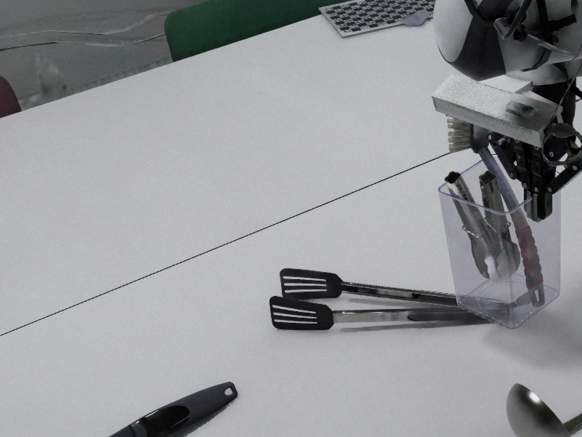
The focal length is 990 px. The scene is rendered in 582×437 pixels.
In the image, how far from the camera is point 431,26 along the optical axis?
6.965 feet

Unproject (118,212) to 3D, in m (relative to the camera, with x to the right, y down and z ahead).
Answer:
(-0.281, -0.009, 1.634)

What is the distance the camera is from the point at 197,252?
1.491 m

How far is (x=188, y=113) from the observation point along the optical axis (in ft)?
6.318

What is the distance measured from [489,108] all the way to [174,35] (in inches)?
59.56

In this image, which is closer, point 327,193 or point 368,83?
point 327,193

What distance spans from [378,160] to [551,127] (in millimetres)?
757

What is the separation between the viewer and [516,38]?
2.626ft

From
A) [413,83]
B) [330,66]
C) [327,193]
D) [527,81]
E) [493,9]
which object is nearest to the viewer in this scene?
[493,9]

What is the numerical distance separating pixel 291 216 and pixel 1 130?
745 millimetres

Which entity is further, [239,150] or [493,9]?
[239,150]

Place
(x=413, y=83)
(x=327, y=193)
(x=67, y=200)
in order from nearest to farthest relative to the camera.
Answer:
(x=327, y=193) < (x=67, y=200) < (x=413, y=83)

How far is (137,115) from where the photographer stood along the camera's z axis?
195.2 centimetres

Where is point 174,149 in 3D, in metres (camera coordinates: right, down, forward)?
(-0.210, -0.124, 1.802)

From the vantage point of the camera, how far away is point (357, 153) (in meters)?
1.684

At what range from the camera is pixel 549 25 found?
801 mm

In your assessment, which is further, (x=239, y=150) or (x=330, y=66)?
(x=330, y=66)

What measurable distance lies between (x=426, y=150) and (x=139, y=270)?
0.523 metres

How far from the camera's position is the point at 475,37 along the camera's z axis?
0.809 m

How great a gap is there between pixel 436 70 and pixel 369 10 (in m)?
0.382

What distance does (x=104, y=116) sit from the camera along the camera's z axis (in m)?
1.972

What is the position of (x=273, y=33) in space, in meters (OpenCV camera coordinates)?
(-0.038, -0.412, 2.225)

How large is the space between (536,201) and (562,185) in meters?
0.048
